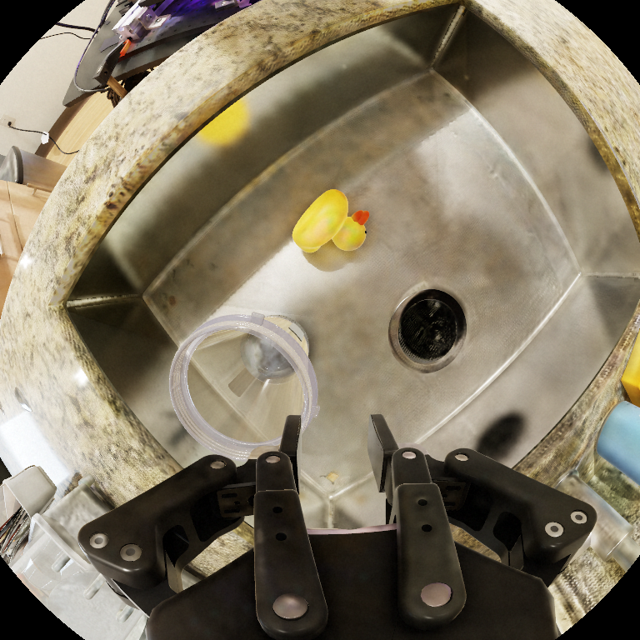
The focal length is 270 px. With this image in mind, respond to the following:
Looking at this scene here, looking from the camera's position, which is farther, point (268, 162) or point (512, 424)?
point (268, 162)

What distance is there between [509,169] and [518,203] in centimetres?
5.0

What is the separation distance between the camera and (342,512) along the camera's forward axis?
300 mm

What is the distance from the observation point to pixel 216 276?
1.014ft

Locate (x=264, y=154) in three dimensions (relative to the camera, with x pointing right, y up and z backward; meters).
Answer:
(-0.059, 0.177, -0.252)

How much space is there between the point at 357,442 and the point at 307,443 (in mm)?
66

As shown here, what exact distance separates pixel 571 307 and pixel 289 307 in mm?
386

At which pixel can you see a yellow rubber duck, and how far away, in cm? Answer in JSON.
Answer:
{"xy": [310, 225], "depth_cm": 24.6}

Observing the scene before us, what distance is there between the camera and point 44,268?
0.511 ft

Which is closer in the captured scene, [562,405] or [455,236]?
[562,405]

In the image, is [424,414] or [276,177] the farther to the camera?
[424,414]

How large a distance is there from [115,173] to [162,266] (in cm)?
16.2

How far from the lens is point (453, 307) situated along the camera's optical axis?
1.008ft

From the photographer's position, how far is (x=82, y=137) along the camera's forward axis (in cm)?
91.4

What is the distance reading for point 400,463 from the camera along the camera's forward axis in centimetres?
7.9

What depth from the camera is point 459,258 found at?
11.81 inches

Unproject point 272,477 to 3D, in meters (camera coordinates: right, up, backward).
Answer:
(-0.014, -0.048, -0.072)

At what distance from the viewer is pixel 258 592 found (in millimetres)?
30
